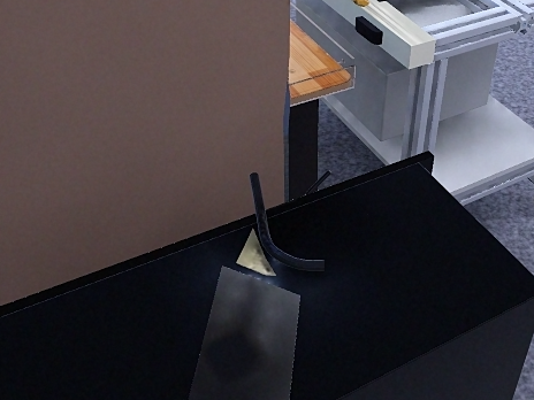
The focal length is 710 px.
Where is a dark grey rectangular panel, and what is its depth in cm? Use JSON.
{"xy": [266, 331], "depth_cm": 58.3}
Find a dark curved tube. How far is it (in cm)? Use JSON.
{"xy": [276, 254], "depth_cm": 64.1}
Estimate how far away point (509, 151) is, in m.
1.384
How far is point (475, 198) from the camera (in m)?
1.335
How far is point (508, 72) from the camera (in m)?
1.980
